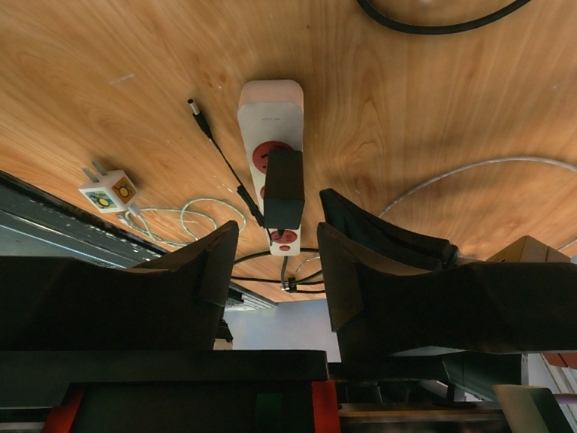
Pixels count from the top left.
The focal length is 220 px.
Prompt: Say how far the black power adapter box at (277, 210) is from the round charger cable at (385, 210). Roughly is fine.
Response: 20 centimeters

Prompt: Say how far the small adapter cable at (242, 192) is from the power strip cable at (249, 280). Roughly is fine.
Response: 36 centimeters

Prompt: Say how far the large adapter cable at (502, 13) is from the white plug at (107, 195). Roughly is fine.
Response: 31 centimeters

